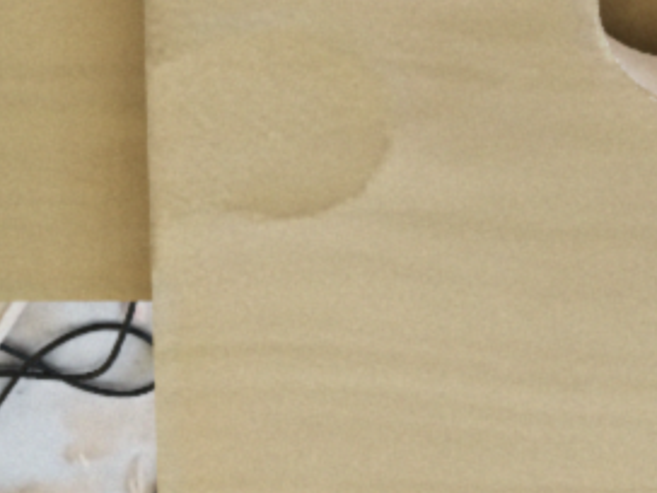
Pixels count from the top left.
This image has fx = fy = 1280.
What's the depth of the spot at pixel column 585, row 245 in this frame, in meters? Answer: 0.190 meters
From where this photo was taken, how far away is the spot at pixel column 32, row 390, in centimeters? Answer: 125.1 centimeters
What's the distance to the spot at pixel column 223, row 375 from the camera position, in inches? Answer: 7.8 inches
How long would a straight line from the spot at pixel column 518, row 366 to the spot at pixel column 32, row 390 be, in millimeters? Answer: 1104 millimeters
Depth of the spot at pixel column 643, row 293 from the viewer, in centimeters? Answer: 19.5 centimeters
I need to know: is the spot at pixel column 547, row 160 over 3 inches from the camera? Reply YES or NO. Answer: YES
